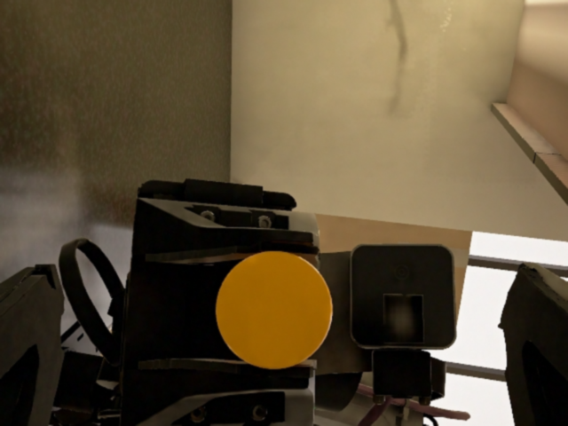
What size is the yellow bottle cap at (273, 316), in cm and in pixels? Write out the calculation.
True size ≈ 2.8 cm
Opposite edges: (273, 251), (273, 368)
Size in pixels = 368 - 251 = 117 px
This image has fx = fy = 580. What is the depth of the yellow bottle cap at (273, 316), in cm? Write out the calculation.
Depth = focal length · true size / size in pixels = 580 · 2.8 / 117 = 13.9 cm
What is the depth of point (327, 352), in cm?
25.1
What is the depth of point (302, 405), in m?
0.184
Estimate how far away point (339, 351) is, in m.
0.252
